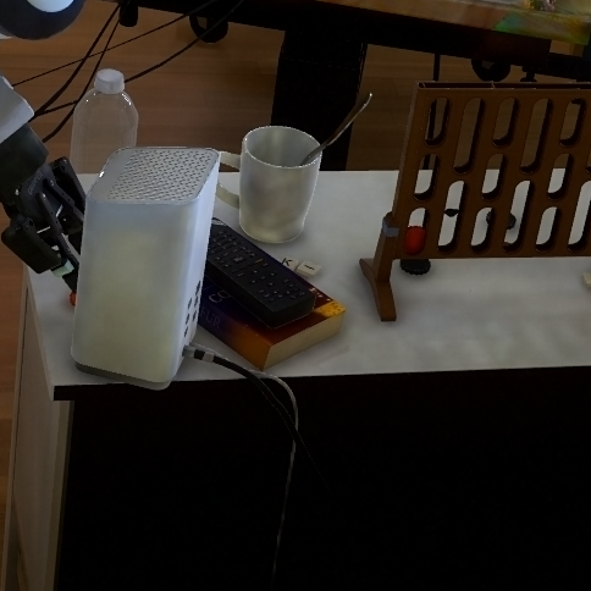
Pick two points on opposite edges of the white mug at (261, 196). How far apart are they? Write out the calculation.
Actual span ≈ 11.8 cm
Edges: (253, 237), (276, 125)
Span in pixels = √((276 - 253)² + (237 - 125)²) = 114 px
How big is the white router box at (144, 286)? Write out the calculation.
Actual span ≈ 22.5 cm
Edges: (141, 386), (149, 146)
Span in pixels = √((149 - 141)² + (386 - 146)²) = 240 px
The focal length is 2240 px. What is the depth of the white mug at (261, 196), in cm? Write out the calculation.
Distance from the camera = focal length × actual span / span in pixels = 2240 × 11.8 / 114 = 231.9 cm
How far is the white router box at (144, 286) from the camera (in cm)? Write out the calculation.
Distance from the camera = focal length × actual span / span in pixels = 2240 × 22.5 / 240 = 210.0 cm
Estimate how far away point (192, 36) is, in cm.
390.8
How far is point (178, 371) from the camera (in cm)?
211.8
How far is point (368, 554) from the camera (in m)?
2.312
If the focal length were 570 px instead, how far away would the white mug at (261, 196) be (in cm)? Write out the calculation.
Distance from the camera = focal length × actual span / span in pixels = 570 × 11.8 / 114 = 59.0 cm
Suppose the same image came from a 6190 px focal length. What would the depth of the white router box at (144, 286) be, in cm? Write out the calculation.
Distance from the camera = focal length × actual span / span in pixels = 6190 × 22.5 / 240 = 580.3 cm
